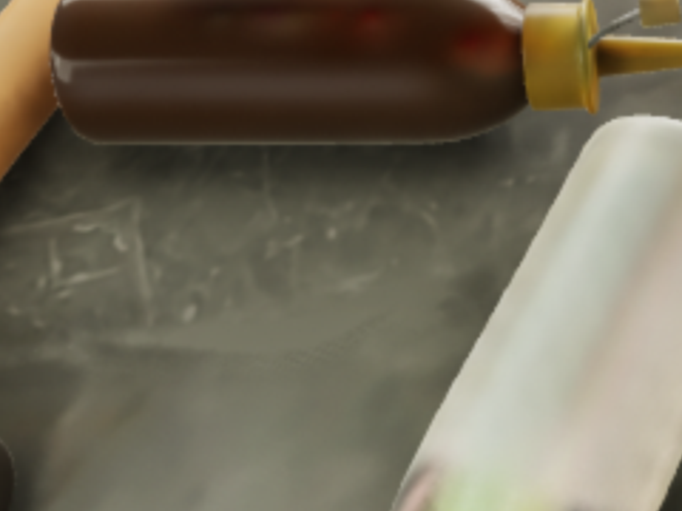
Operator: What distance separates the white squeeze bottle at x=595, y=350 from the brown bottle at x=132, y=44? A rough figure will do. Use a full sentence.
Robot: The Euclidean distance from the white squeeze bottle at x=595, y=350 to the brown bottle at x=132, y=44 measures 14cm.
Operator: What distance separates the spot at x=365, y=146 from the spot at x=32, y=373? A rough figure will do. Use a full sentence.
Robot: The Euclidean distance from the spot at x=365, y=146 to the spot at x=32, y=373 measures 9cm.
Operator: What distance separates the spot at x=373, y=265 from the spot at x=26, y=256? A rough figure will do. Use a full sentence.
Robot: The Euclidean distance from the spot at x=373, y=265 to the spot at x=26, y=256 measures 9cm.
Operator: What distance separates the spot at x=490, y=117 from the spot at x=61, y=92? A rough figure will do. Use a full sentence.
Robot: The Euclidean distance from the spot at x=490, y=117 to the spot at x=61, y=92 measures 10cm.
